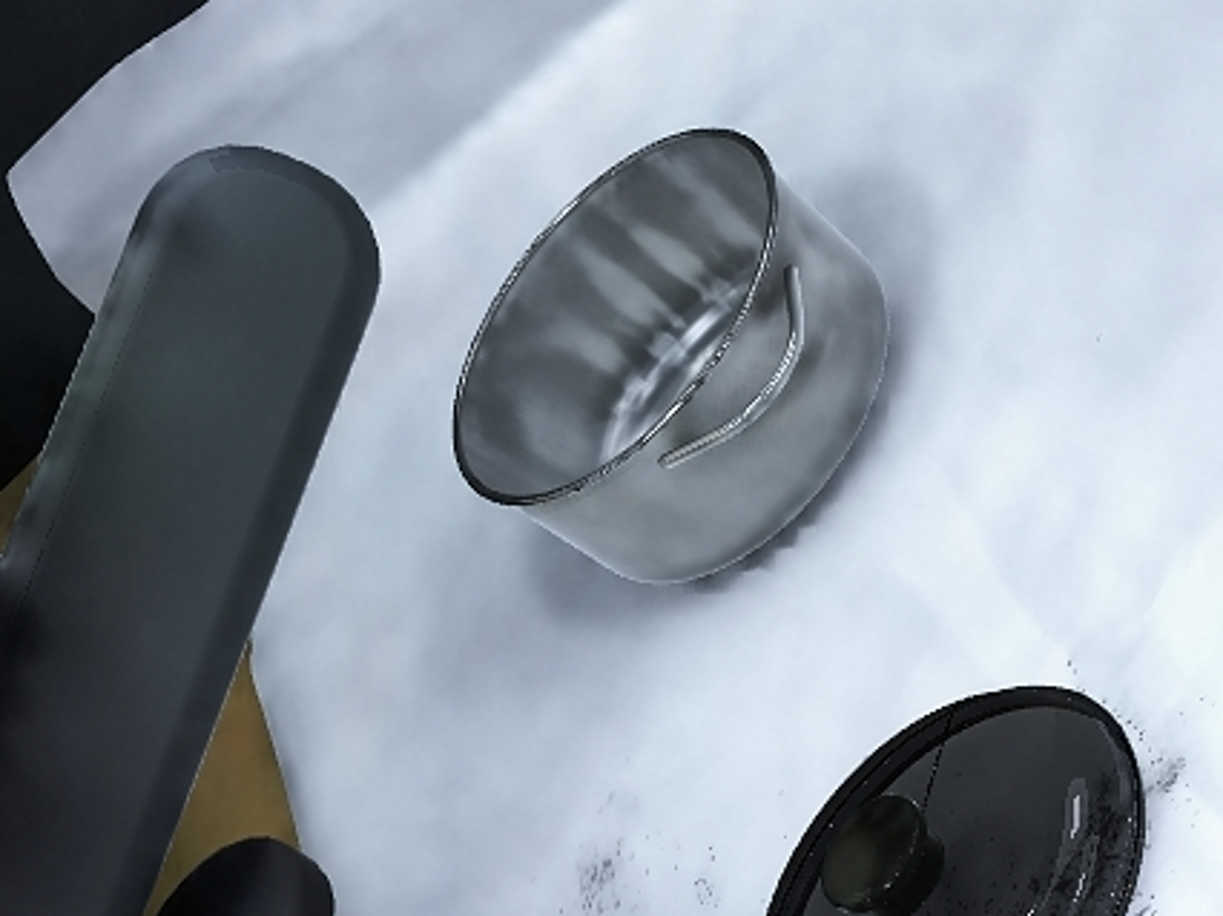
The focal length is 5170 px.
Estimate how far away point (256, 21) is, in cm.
164.0
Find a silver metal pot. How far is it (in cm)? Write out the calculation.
Pixel: (661, 328)
Edges: (525, 514), (823, 216)
Span in pixels = sqrt((823 - 525)^2 + (514 - 216)^2) = 421 px
Real span ≈ 11.4 cm
Distance from the camera = focal length * real span / span in pixels = 5170 * 11.4 / 421 = 140.0 cm
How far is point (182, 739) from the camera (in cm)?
59.8
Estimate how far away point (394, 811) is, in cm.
146.9
